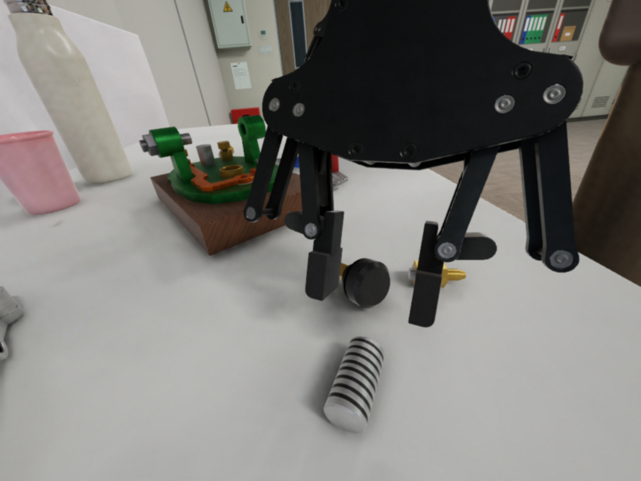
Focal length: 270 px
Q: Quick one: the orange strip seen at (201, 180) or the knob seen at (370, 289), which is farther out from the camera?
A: orange strip
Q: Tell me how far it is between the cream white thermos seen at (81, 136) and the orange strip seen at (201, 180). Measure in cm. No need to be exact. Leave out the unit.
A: 27
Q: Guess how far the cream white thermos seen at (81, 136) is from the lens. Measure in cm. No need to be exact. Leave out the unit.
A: 37
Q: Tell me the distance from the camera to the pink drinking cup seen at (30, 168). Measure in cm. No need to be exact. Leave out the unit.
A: 29
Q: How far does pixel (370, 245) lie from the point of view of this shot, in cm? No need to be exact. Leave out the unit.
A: 21
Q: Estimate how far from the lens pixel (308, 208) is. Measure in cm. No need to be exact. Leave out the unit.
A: 10
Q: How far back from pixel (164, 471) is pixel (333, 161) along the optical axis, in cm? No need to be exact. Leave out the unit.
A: 26
